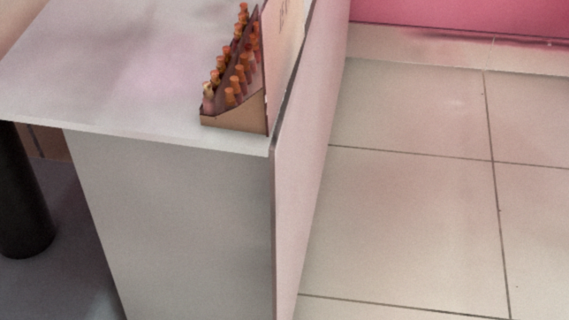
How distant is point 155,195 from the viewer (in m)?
1.033

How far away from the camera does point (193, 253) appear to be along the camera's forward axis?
113.2cm

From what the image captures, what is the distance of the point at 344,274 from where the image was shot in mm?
1642

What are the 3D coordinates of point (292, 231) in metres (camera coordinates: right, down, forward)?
(0.015, 0.139, 1.247)

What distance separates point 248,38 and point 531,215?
1134 mm

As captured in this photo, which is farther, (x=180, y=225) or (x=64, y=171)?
(x=64, y=171)

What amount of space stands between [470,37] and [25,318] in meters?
1.613

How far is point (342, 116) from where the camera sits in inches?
81.12

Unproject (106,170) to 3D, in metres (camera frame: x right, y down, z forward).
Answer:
(-0.281, 0.016, 1.010)

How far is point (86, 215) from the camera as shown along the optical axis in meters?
1.453

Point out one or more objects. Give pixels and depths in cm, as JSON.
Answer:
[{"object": "display rack", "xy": [285, 45], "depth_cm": 91.1}, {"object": "small bottle", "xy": [208, 99], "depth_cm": 87.4}]

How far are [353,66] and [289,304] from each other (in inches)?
42.31

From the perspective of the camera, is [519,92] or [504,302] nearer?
[504,302]

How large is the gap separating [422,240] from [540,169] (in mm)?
467

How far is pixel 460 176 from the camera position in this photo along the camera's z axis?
187.8 cm

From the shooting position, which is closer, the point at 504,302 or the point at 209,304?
the point at 209,304

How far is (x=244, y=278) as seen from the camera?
1161mm

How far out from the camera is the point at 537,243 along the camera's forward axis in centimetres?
170.8
